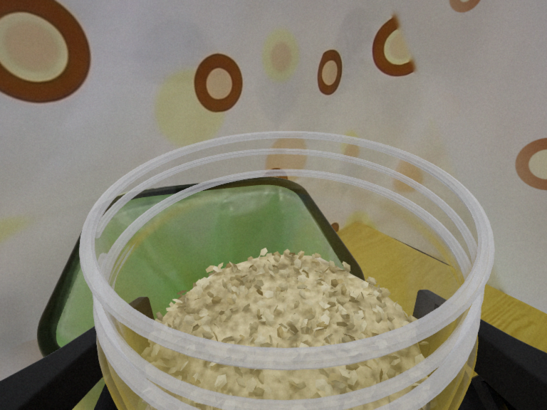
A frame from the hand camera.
### depth of the point at (201, 319)
Roughly 3.9 in

### depth of the point at (50, 347)
Roughly 7.6 in

### depth of the point at (284, 300)
Roughly 4.3 in

